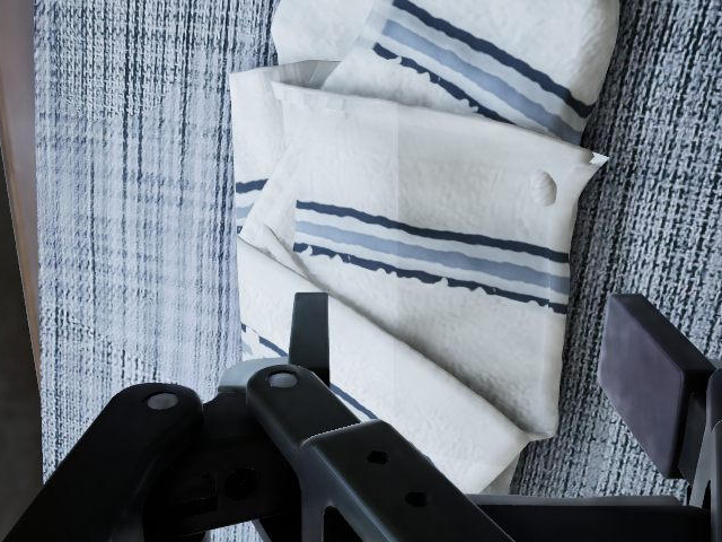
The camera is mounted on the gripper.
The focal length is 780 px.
[INFO] the surface at column 36, row 305 distance (gripper tips): 0.188 m
[INFO] distance from fingertips to the surface at column 459, row 200: 0.060 m
[INFO] fingertip-to-surface at column 293, row 15 lateral offset: left by 0.040 m
[INFO] the surface at column 293, row 15 vertical offset from gripper line, end-effector frame: up by 0.062 m
